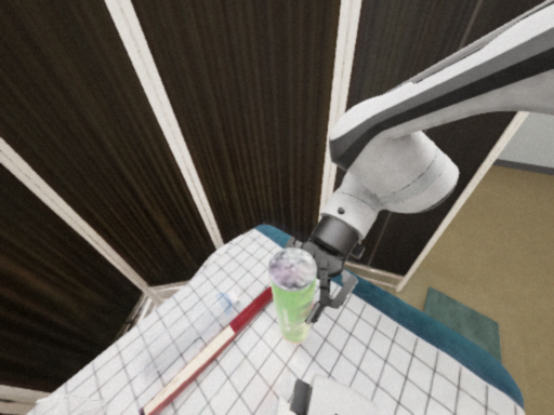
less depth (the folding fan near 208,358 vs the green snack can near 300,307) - the green snack can
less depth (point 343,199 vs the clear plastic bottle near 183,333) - point 343,199
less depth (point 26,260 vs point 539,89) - point 539,89
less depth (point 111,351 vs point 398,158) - point 398,158
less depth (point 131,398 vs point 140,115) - point 131,398
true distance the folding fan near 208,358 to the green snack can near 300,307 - 0.29 m
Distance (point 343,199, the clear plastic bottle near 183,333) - 0.44 m
